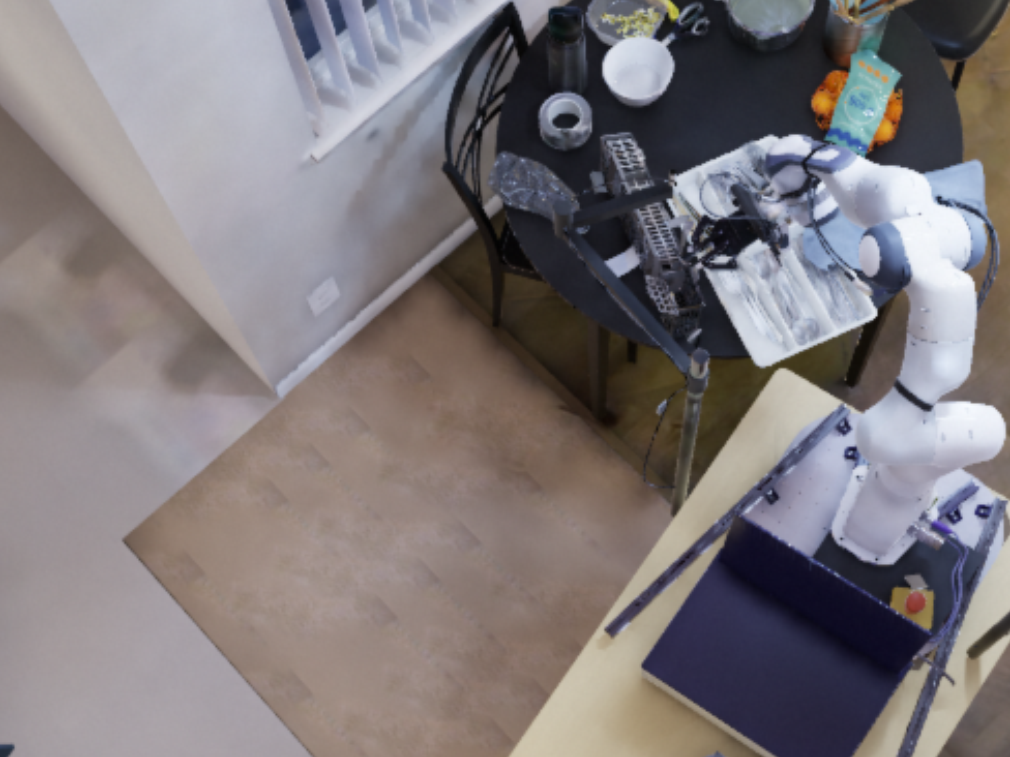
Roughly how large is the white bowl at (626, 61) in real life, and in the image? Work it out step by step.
Real size: about 15.3 cm
Edge pixels: (613, 45), (661, 92)
Size in pixels = sqrt((661 - 613)^2 + (92 - 45)^2) = 67 px
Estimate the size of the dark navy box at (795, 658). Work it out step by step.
Real size: about 42.0 cm
Edge pixels: (691, 589), (879, 713)
Size in pixels = sqrt((879 - 691)^2 + (713 - 589)^2) = 225 px
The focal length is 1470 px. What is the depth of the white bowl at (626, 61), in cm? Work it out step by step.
Depth = focal length * real size / size in pixels = 1470 * 15.3 / 67 = 335.7 cm
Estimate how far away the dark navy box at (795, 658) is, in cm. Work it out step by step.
Depth = focal length * real size / size in pixels = 1470 * 42.0 / 225 = 274.4 cm
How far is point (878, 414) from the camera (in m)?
2.581
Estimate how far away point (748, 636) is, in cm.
280.8
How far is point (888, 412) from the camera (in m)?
2.568
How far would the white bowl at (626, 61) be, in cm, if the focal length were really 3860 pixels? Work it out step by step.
Depth = focal length * real size / size in pixels = 3860 * 15.3 / 67 = 881.5 cm
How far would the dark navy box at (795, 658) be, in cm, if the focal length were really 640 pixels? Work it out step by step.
Depth = focal length * real size / size in pixels = 640 * 42.0 / 225 = 119.5 cm
